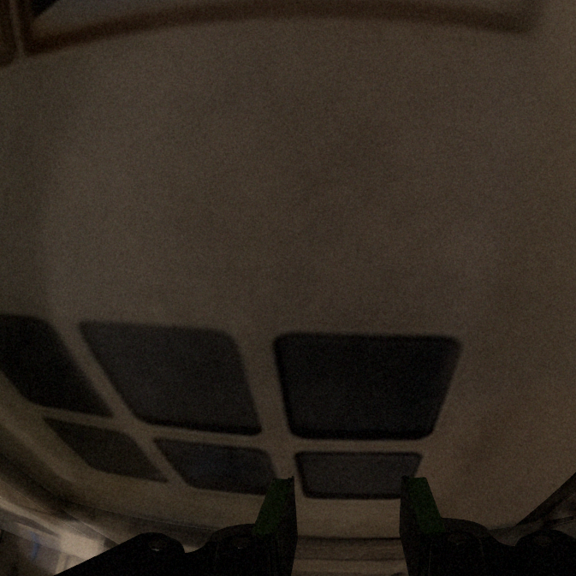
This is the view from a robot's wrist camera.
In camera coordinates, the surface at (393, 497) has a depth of 32.1 cm.
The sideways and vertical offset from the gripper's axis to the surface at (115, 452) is 18.6 cm to the left and 5.8 cm down.
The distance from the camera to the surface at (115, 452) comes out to 28.2 cm.
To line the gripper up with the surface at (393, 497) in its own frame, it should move 4.0 cm to the right and 10.2 cm down.
